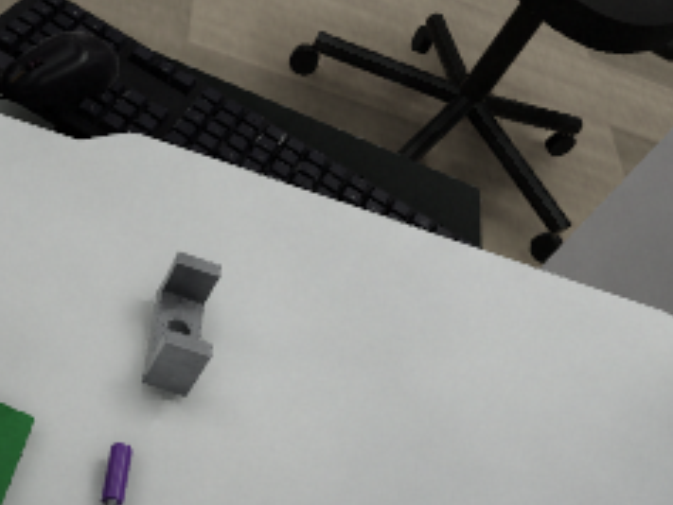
Input: The mouse seen at 72,63 vs the grey u-shaped block seen at 171,307: is the first one nearer the camera?
Output: no
Input: Estimate the camera's range to the spot at pixel 61,12.
Output: around 840 mm
Input: Order the spot at pixel 188,95 and the spot at pixel 18,463 by distance to the camera: which is closest?
Output: the spot at pixel 18,463
Input: What distance separates the spot at pixel 467,336 from the camera?
Output: around 668 mm
Input: From where the camera stands, is the spot at pixel 552,313 or the spot at pixel 299,458 closer?
Output: the spot at pixel 299,458
Input: camera to the spot at pixel 336,353 distance pls
Output: around 605 mm
